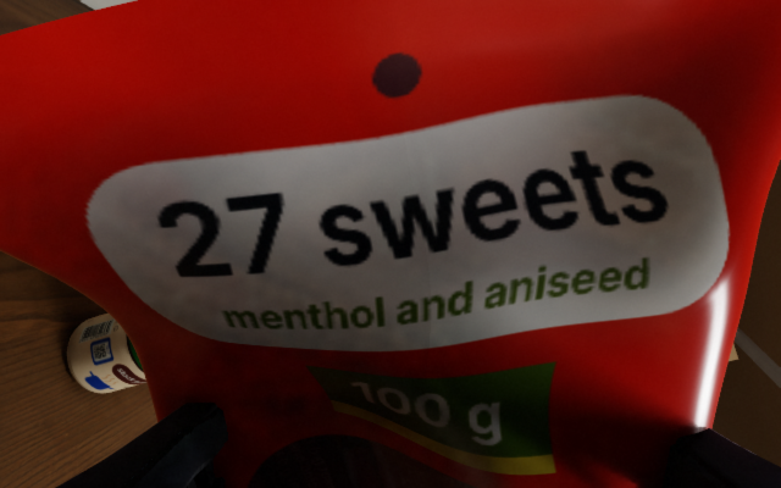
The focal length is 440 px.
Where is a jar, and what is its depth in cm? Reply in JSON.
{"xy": [105, 359], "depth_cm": 34.1}
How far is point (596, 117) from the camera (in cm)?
5.9
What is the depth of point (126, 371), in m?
0.344
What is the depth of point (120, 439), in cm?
37.7
